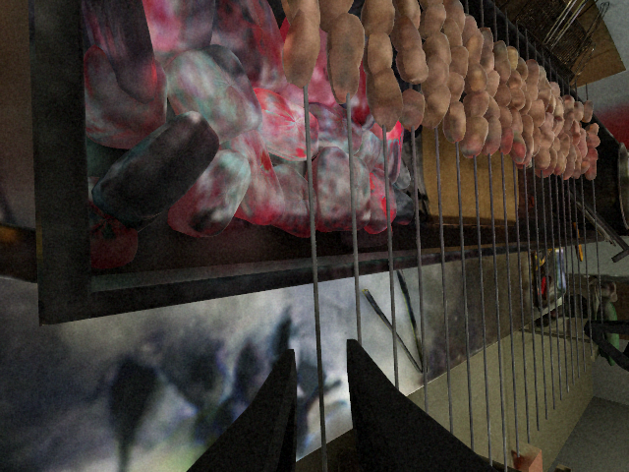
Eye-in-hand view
deeper object, the charcoal ember at (257, 207) vs the meat skewer at (298, 45): the charcoal ember
the spot at (198, 209) depth (from camera): 15.6 centimetres
the spot at (257, 320) distance to camera: 39.0 centimetres
farther one between the spot at (98, 234) and the spot at (412, 196): the spot at (412, 196)
